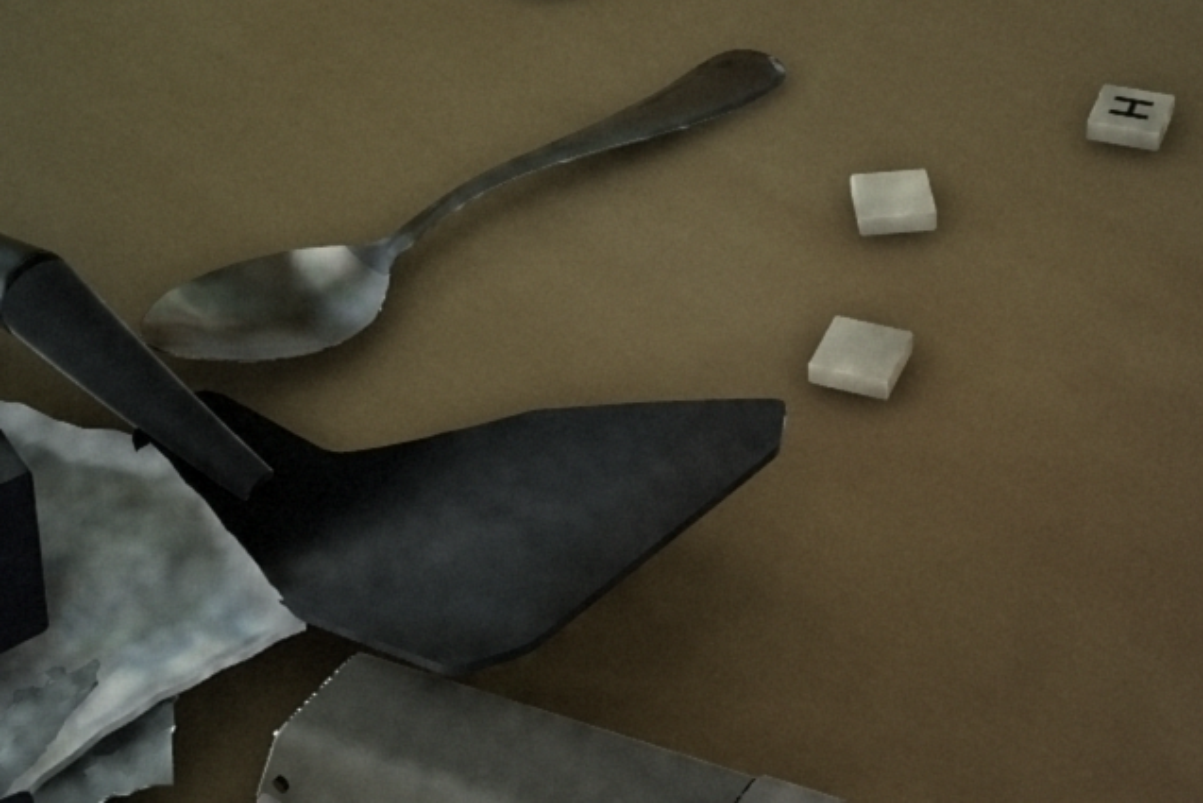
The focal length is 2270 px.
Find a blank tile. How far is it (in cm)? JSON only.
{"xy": [847, 354], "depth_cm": 51.0}
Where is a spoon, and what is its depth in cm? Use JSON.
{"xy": [308, 288], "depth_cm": 54.2}
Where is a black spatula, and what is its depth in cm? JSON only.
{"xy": [423, 571], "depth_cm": 43.0}
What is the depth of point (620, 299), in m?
0.539
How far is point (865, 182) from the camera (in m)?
0.561
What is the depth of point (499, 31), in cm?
63.6
